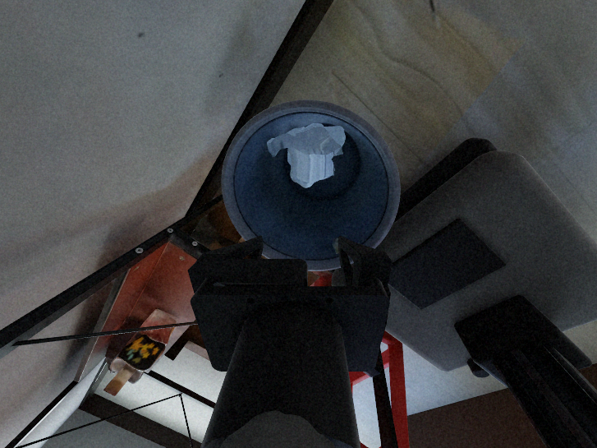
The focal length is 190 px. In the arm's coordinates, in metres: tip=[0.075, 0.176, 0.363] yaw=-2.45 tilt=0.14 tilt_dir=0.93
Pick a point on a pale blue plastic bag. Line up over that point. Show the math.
Pale blue plastic bag: pixel (307, 156)
Going straight down, the gripper lands at: (321, 174)
Offset right in the image ≈ -0.037 m
Offset up in the image ≈ 0.037 m
Image right, in the arm's axes = (cos(yaw), sin(yaw)) = (cos(-2.45), sin(-2.45)) = (-0.770, -0.638)
Image up, in the arm's axes = (-sin(yaw), cos(yaw)) = (0.638, -0.770)
Move = offset right × image right + offset up × image up = -0.037 × (-0.770, -0.638) + 0.037 × (0.638, -0.770) = (0.052, -0.005) m
Goal = tip + move = (0.075, 0.176) + (0.052, -0.005) = (0.127, 0.171) m
Length of the move = √(0.052² + (-0.005)²) = 0.052 m
Lined up before the move (within 0.02 m)? 0.052 ≥ 0.02, so no
